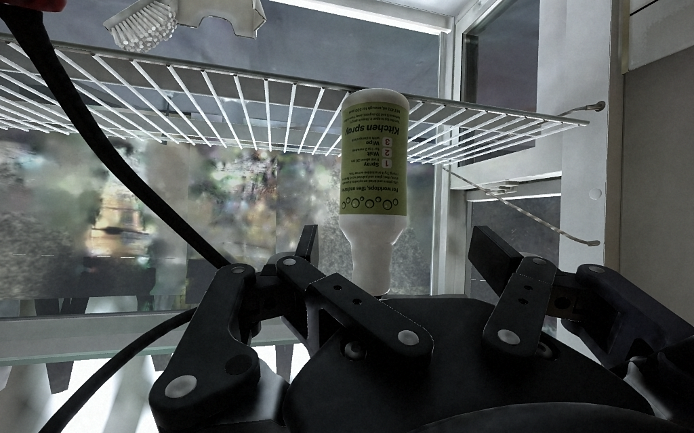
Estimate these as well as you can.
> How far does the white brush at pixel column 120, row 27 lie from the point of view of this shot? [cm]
32.0
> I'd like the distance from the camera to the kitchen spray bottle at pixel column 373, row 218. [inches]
9.5
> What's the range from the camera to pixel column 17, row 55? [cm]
24.7
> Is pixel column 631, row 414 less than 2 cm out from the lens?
no
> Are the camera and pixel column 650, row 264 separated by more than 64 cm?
no
